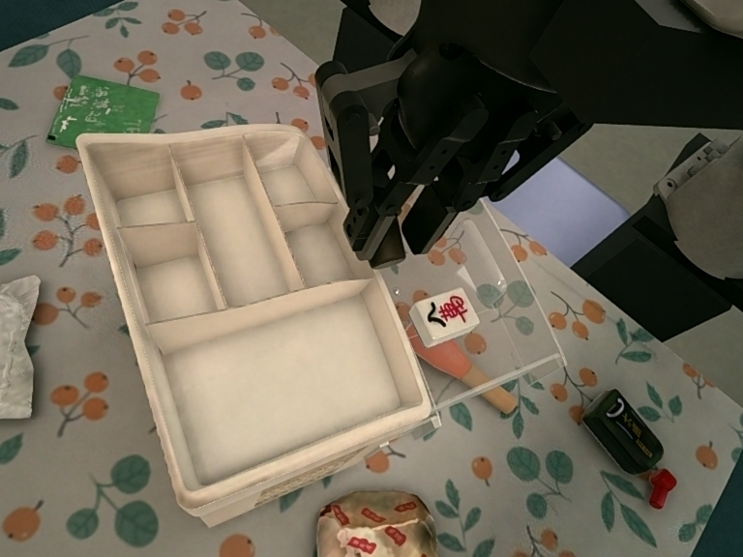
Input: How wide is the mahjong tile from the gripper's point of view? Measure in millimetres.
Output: Around 46 millimetres, I'd say.
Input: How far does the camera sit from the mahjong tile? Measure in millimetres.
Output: 416 millimetres or so.
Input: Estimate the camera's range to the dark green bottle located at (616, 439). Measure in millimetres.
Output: That's 533 millimetres.
